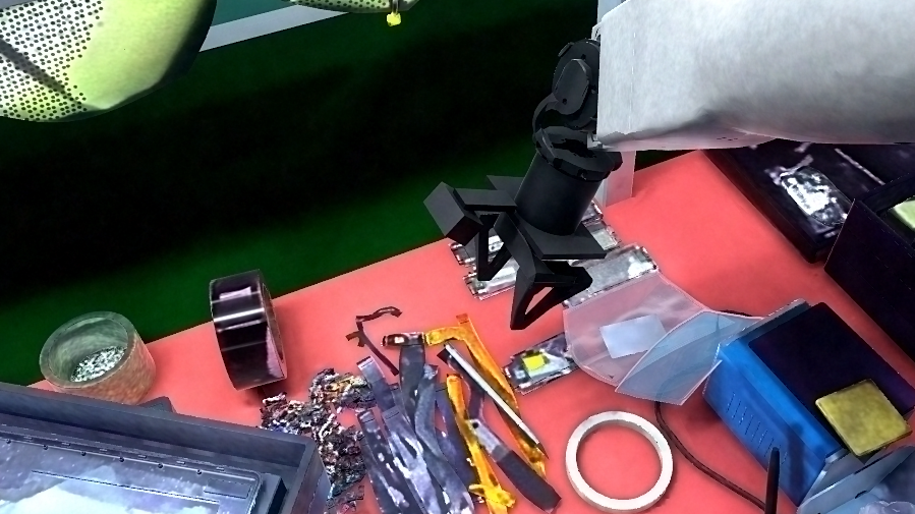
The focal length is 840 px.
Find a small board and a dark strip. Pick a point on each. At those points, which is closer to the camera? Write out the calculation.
Small board: at (523, 366), depth ≈ 87.8 cm
Dark strip: at (381, 491), depth ≈ 78.9 cm
Compare the depths: 78.9 < 87.8
Answer: dark strip
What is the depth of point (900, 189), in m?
0.902
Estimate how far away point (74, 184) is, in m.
1.060
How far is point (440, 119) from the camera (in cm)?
114.2
